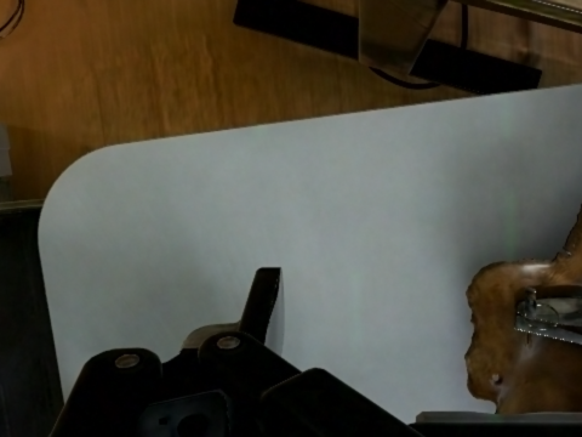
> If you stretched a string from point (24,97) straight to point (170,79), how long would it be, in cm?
35 centimeters.
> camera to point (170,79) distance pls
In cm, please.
128 centimeters.
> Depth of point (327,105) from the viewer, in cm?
123 centimeters.
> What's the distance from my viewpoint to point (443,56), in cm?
107 centimeters.
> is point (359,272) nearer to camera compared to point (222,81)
Yes.
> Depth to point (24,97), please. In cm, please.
133 centimeters.
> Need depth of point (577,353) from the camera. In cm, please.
49 centimeters.
